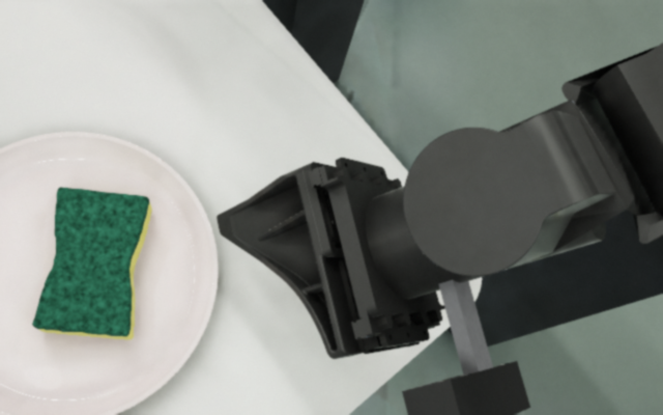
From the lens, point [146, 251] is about 517 mm away.
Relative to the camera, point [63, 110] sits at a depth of 539 mm.
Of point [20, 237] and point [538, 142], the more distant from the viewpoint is point [20, 237].
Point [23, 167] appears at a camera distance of 520 mm.
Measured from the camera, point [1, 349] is 490 mm away.
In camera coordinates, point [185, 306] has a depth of 511 mm.
